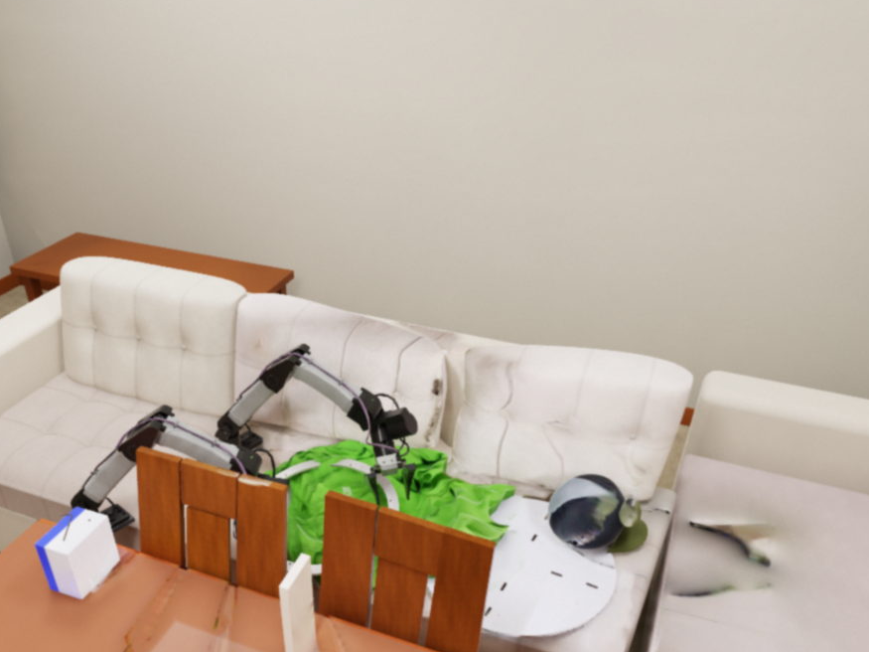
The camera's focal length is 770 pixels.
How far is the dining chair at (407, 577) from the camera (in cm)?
145.5
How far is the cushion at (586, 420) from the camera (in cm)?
198.2
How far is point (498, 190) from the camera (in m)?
2.950
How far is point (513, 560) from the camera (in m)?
1.897
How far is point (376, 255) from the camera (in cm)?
331.0
